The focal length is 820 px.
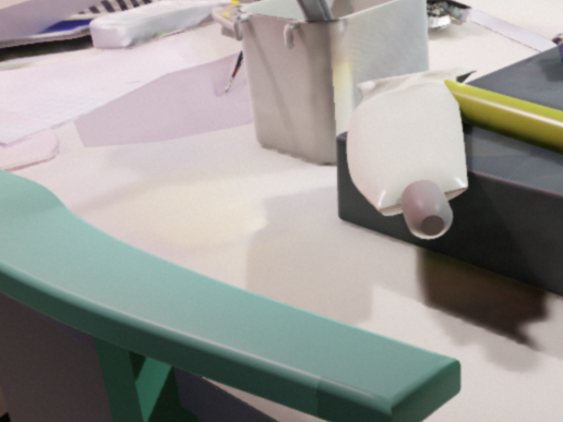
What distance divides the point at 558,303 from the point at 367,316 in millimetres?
70

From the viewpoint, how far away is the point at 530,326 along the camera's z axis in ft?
0.961

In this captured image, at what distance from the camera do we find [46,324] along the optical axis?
40.4 centimetres

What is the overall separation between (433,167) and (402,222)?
0.054 metres

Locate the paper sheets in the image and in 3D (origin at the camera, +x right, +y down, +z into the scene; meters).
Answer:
(75, 82), at (-0.160, -0.100, 0.639)

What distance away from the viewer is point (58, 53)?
732 millimetres

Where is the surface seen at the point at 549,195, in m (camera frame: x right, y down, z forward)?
(0.096, -0.006, 0.292)

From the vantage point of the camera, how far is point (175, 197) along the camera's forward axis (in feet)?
1.397

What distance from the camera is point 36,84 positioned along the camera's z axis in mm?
645

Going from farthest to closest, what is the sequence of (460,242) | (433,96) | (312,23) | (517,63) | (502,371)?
1. (517,63)
2. (312,23)
3. (433,96)
4. (460,242)
5. (502,371)

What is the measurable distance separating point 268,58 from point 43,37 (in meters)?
0.359

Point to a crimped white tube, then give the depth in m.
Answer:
(417, 135), 0.325 m

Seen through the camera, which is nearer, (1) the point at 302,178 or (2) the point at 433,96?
(2) the point at 433,96

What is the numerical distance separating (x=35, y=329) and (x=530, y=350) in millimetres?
246

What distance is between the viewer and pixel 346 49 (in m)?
0.414

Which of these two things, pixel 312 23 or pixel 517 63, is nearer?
pixel 312 23

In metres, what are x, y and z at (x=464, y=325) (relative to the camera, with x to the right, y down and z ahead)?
(0.066, 0.041, 0.298)

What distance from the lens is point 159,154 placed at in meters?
0.483

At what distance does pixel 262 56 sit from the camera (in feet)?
1.451
